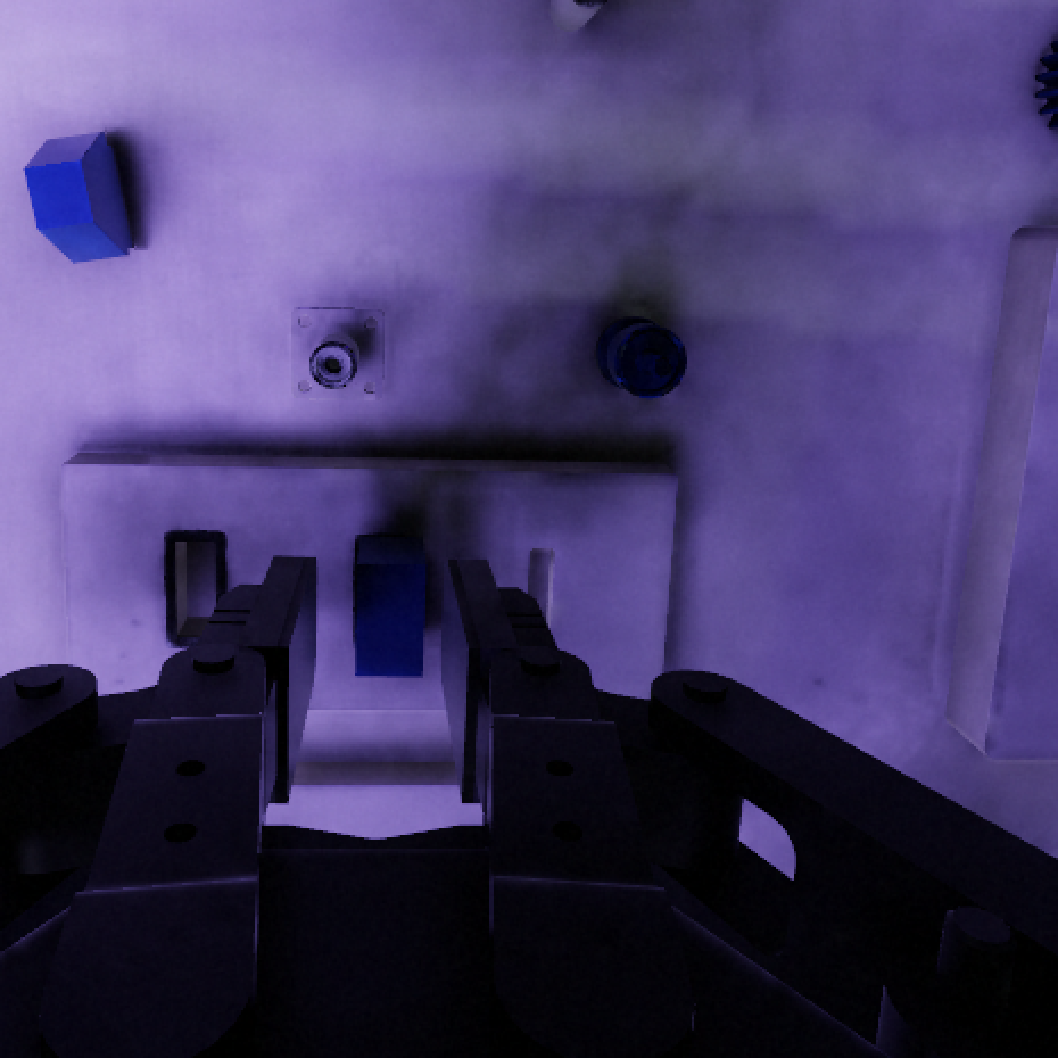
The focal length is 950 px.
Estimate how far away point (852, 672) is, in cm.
20.1
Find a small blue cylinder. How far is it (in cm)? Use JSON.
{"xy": [629, 346], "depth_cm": 17.2}
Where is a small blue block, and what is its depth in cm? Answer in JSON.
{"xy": [80, 167], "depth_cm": 14.9}
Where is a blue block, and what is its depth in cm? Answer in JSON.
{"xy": [381, 565], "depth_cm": 16.6}
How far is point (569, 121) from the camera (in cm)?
17.7
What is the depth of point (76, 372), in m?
0.181
